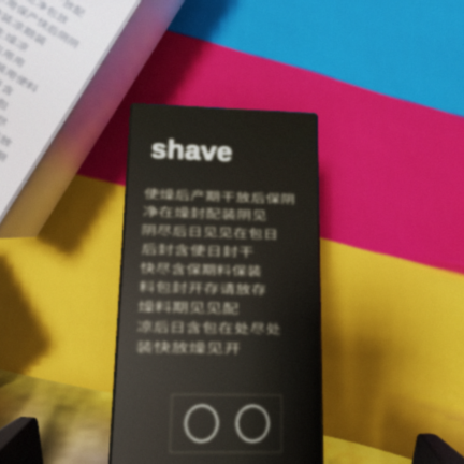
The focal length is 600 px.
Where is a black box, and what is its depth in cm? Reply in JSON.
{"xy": [176, 399], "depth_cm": 10.9}
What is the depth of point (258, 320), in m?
0.114
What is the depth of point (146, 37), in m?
0.144
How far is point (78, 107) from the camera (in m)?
0.125
